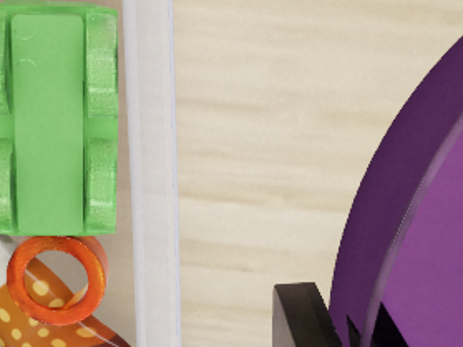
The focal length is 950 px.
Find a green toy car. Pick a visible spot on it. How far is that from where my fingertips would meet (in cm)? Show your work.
Where the fingertips would meet: at (320, 334), depth ~ 17.3 cm
Green toy car: at (27, 83), depth ~ 37.2 cm
Forward = object depth - fingertip depth = 37.2 - 17.3 = 19.9 cm
Right of the fingertips ~ -8.0 cm
Down from the fingertips ~ -8.1 cm
Straight-line distance = sqrt(forward**2 + right**2 + down**2) = sqrt(19.9**2 + (-8.0)**2 + (-8.1)**2) = 22.9 cm
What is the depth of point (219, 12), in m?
0.386
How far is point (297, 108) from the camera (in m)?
0.399
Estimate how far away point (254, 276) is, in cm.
42.9
